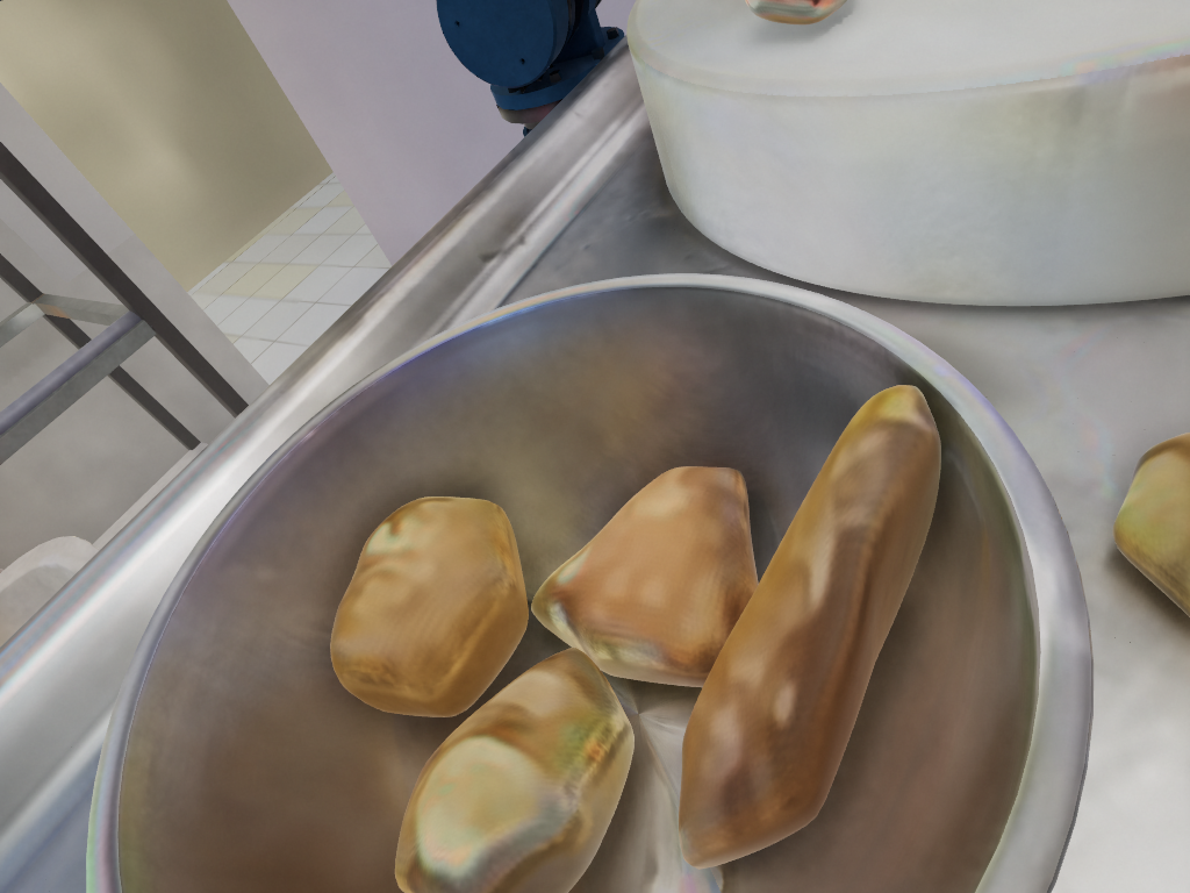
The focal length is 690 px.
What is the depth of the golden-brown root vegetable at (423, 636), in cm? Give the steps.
Actual span ~ 5.7 cm
Edges: (392, 712), (481, 500)
Span in the image = sqrt((481 - 392)**2 + (712 - 500)**2) = 230 px
Depth = focal length * actual span / span in the image = 690 * 5.7 / 230 = 17.1 cm
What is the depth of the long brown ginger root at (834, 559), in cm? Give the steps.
Actual span ~ 9.5 cm
Edges: (716, 865), (902, 384)
Span in the image = sqrt((902 - 716)**2 + (865 - 384)**2) = 516 px
Depth = focal length * actual span / span in the image = 690 * 9.5 / 516 = 12.7 cm
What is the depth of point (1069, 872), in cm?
13.6
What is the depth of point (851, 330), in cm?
14.6
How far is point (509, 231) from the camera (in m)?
0.376
